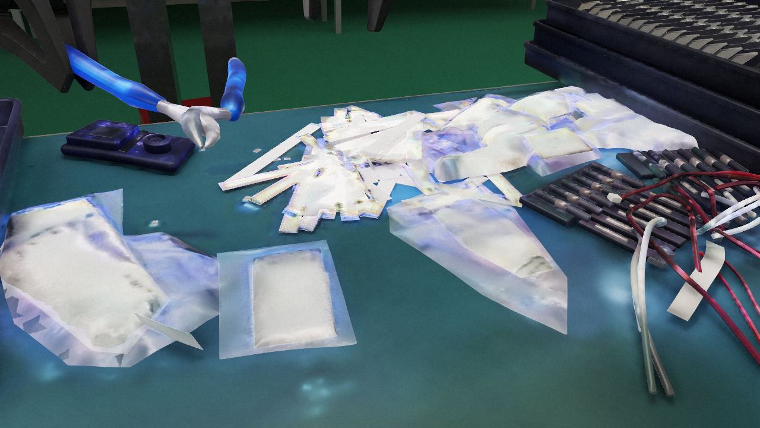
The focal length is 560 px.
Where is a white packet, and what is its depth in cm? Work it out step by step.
Position in the image: (269, 296)
Opposite edges: (220, 305), (342, 291)
Apparent size = √((342 - 220)² + (305 - 291)²) = 123 px
Physical size ≈ 7.5 cm
Distance from the camera = focal length × physical size / apparent size = 560 × 7.5 / 123 = 34.1 cm
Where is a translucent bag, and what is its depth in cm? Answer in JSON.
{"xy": [454, 240], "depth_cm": 40.7}
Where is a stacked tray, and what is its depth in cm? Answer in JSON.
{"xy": [681, 60], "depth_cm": 57.4}
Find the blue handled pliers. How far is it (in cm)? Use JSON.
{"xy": [79, 63], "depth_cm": 26.7}
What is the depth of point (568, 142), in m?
0.53
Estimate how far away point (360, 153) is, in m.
0.51
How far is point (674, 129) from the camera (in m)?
0.56
